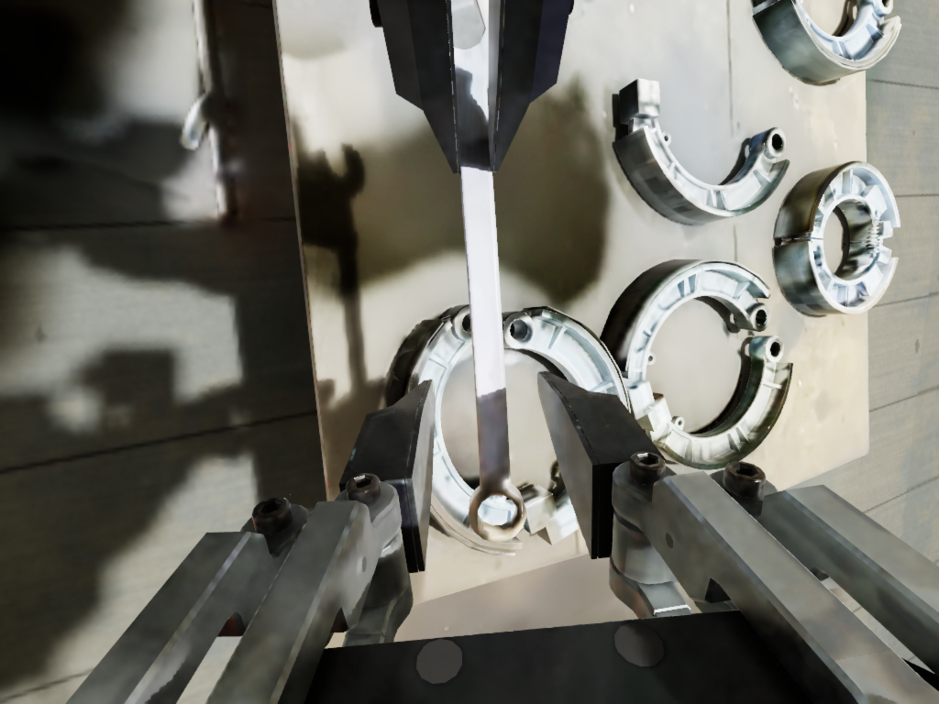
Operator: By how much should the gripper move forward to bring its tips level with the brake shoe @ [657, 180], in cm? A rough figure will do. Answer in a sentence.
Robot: Depth-wise, along the approach, the brake shoe @ [657, 180] lies in front of the fingers by 15 cm.
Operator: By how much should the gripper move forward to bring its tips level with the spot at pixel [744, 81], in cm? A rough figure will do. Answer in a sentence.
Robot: Depth-wise, along the approach, the spot at pixel [744, 81] lies in front of the fingers by 22 cm.
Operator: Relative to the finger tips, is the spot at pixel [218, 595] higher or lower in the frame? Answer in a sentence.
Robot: The spot at pixel [218, 595] is lower in the frame.
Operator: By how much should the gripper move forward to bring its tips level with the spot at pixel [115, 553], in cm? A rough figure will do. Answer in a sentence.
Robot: Depth-wise, along the approach, the spot at pixel [115, 553] lies in front of the fingers by 19 cm.
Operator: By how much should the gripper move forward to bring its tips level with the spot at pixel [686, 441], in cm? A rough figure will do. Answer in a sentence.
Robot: Depth-wise, along the approach, the spot at pixel [686, 441] lies in front of the fingers by 12 cm.
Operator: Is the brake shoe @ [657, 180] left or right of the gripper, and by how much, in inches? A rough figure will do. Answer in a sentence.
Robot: The horizontal offset in the image from the tool tip to the brake shoe @ [657, 180] is 4 in right.
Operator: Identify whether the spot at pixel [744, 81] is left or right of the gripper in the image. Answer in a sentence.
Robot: To bring the tool in line with the spot at pixel [744, 81], nudge it right.
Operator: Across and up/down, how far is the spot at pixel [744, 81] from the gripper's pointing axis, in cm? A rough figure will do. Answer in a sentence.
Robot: To line the gripper up with the spot at pixel [744, 81] in its own frame, it should move 18 cm right and 12 cm up.
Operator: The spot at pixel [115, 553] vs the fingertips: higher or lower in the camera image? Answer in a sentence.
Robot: In the camera image, the spot at pixel [115, 553] appears lower than the fingertips.
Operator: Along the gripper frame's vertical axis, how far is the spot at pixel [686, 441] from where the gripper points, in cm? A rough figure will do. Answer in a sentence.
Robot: The up/down offset of the spot at pixel [686, 441] from the tool axis, in the tool frame, is 9 cm down.
